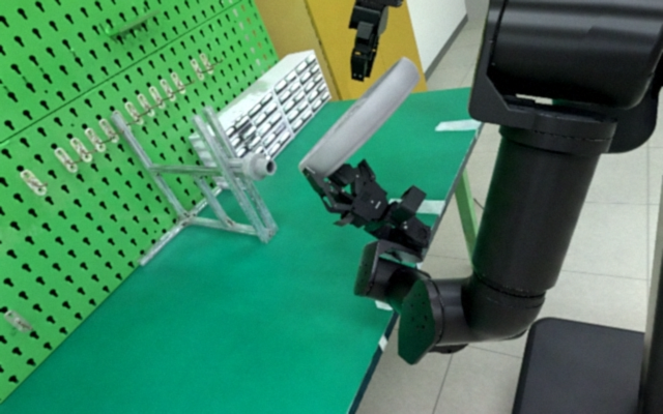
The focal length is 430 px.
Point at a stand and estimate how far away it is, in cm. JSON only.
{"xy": [258, 172], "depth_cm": 101.1}
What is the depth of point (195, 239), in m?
1.357
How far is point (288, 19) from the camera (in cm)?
186.4
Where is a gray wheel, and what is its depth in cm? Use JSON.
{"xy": [343, 147], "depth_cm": 70.4}
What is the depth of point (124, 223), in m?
1.307
